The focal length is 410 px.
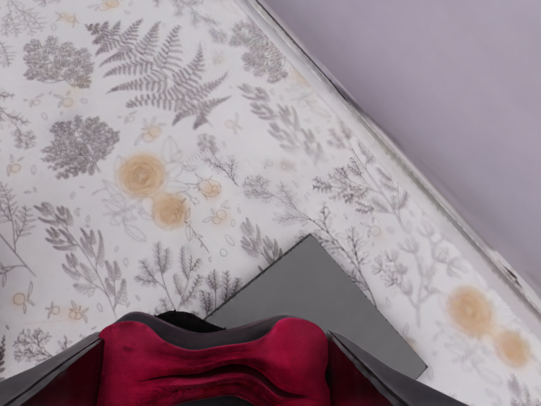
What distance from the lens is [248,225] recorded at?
33.8cm

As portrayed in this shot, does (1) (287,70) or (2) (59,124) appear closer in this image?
(2) (59,124)

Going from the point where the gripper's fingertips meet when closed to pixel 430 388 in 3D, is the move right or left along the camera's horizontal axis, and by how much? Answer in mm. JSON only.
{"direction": "right", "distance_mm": 51}

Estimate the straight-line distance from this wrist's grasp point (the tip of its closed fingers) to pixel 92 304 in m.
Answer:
0.207

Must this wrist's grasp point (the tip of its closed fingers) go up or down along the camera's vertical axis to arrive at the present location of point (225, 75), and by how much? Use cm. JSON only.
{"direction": "up", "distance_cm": 16.0}

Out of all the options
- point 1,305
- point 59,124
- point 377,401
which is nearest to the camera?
point 377,401

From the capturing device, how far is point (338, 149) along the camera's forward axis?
1.229ft

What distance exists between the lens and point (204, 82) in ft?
1.266

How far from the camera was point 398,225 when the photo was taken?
353mm

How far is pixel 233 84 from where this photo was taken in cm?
38.9

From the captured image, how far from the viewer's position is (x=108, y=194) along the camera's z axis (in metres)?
0.335

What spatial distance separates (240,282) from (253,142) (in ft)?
0.411

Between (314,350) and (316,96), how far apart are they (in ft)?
0.992

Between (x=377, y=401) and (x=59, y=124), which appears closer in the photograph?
(x=377, y=401)

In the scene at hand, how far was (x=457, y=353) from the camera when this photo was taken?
31.7 centimetres

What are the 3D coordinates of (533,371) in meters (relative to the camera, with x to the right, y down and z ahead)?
(0.204, 0.131, 0.318)

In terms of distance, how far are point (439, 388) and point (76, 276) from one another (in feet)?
0.933

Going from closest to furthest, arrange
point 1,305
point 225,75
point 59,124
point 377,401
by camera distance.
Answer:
point 377,401 → point 1,305 → point 59,124 → point 225,75

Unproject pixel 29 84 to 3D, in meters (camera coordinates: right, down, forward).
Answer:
(-0.214, -0.106, 0.365)

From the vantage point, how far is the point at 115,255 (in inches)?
12.50

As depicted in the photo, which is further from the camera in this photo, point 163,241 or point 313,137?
point 313,137

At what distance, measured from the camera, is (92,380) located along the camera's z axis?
116 mm

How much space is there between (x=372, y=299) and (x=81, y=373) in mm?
257

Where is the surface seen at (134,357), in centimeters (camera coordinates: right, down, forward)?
(-4.1, 4.6, 12.3)

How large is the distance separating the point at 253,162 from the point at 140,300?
0.146m

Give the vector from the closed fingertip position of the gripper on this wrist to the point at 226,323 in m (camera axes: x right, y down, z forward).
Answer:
(-0.015, 0.046, 0.157)

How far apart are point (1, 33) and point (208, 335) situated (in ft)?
1.283
